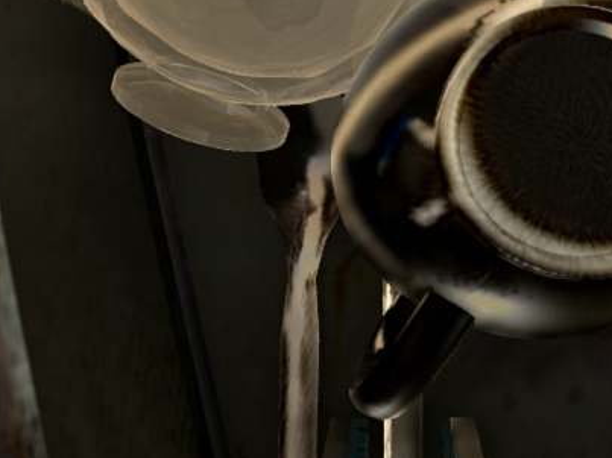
What's the distance to the black mug at [583, 167] from the camera position?
Answer: 117 millimeters
What's the distance to pixel [585, 18] from the camera position?
Answer: 113 millimeters
What's the distance to pixel [483, 35] from the camera position?
Answer: 115 millimeters
